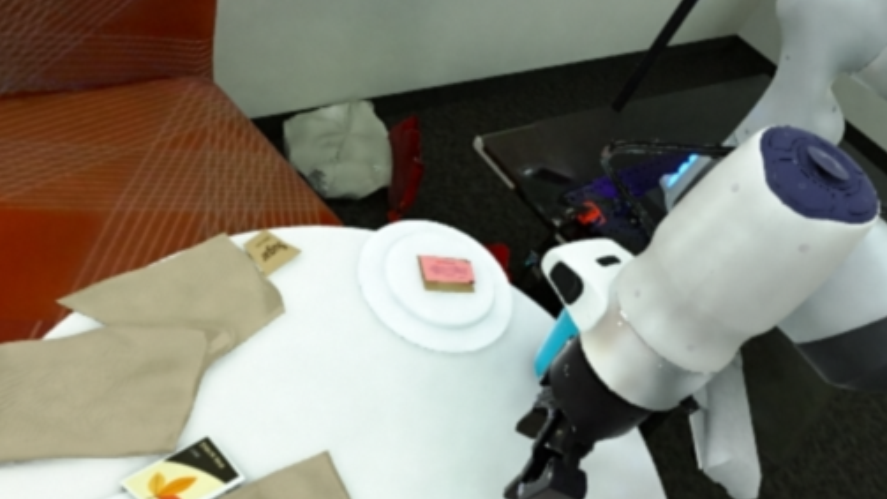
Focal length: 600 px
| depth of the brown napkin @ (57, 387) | 17.9 inches. |
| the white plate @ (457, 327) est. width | 7.3 inches. |
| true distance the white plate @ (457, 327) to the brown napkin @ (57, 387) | 13.8 inches. |
